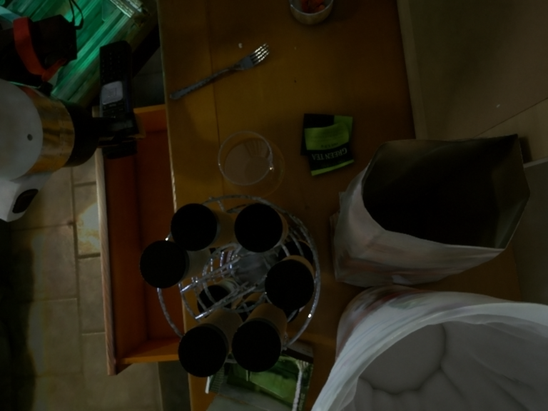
1. What's the spatial distance between the bag near (472, 220) and pixel (437, 190)? In inches, please.
3.0 inches
2. How far is the bag near (472, 220) from me, looking through this camera? In inches, please.
15.8 inches
3. What is the distance between the camera and the spice rack near (245, 264)? In inches, please.
21.7 inches
